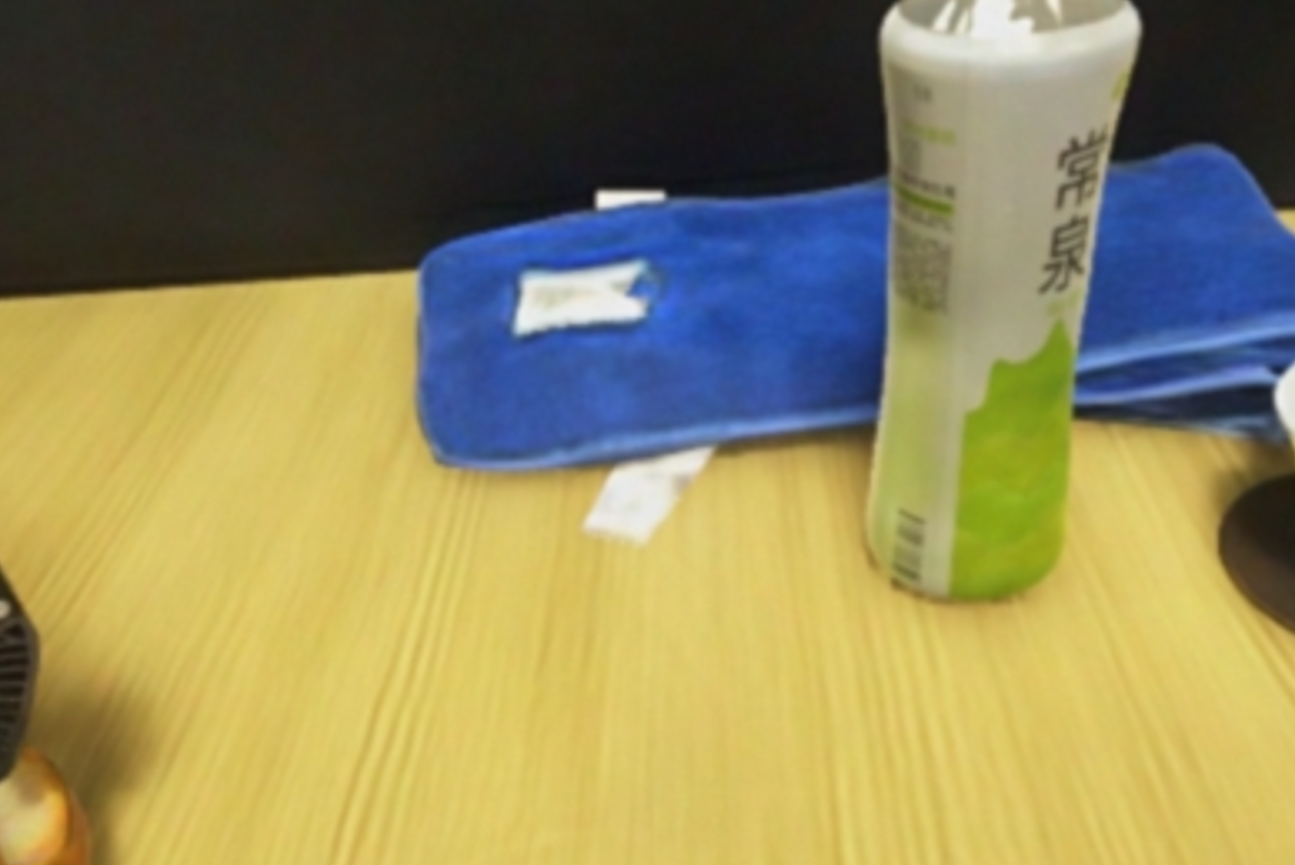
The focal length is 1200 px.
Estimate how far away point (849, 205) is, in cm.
53.1
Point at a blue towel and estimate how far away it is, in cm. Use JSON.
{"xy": [582, 302], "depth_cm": 48.8}
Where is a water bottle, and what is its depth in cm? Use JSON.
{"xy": [982, 425], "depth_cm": 34.2}
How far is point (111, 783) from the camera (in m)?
0.351
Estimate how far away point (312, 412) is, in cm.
51.1
